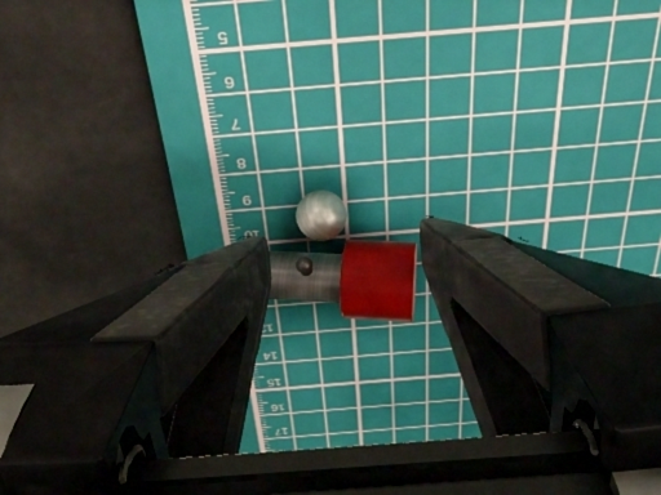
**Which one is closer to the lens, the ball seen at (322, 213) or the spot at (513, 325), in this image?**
Closer: the spot at (513, 325)

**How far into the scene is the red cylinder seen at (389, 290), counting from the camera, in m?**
Approximately 0.18 m.

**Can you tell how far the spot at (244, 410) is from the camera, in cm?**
I'd say 15 cm.

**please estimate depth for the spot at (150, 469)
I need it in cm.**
It's about 9 cm away.

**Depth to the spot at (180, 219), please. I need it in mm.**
It's about 189 mm away.

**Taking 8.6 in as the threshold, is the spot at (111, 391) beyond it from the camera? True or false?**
False

